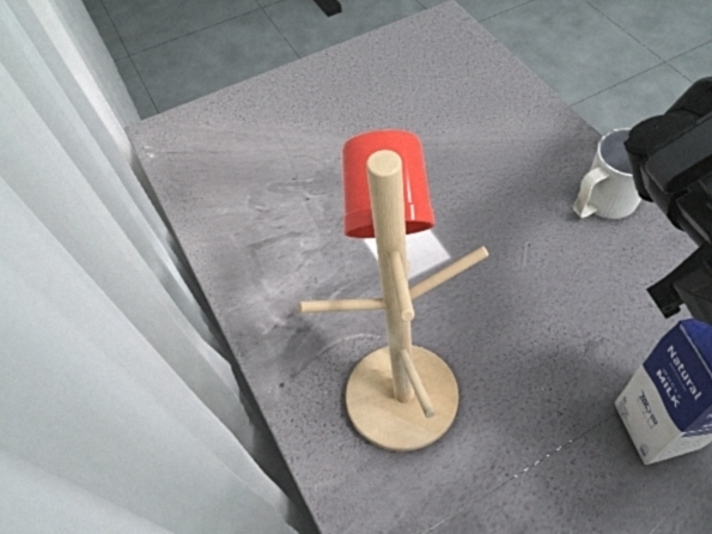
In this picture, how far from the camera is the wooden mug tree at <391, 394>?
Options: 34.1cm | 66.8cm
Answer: 66.8cm
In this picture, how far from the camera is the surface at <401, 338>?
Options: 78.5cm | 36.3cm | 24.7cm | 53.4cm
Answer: 53.4cm
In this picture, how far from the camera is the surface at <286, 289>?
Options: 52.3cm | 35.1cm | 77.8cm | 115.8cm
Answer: 77.8cm
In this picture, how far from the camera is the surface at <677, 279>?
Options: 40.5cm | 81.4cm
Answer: 40.5cm
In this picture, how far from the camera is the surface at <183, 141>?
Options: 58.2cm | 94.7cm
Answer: 94.7cm
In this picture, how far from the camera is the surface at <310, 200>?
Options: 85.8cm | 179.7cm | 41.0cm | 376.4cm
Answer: 85.8cm
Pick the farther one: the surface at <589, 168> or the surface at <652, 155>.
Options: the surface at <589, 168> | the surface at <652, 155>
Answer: the surface at <589, 168>
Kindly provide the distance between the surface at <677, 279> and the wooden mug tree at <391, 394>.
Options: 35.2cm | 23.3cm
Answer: 35.2cm
